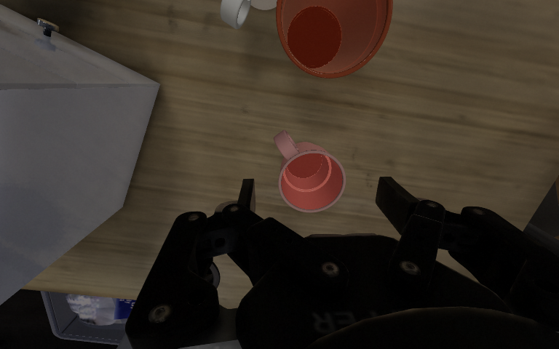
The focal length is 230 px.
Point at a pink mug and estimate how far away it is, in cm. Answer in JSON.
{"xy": [313, 169], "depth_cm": 27.3}
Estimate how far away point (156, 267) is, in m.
0.078
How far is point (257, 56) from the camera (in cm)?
23.0
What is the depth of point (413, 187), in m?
0.287
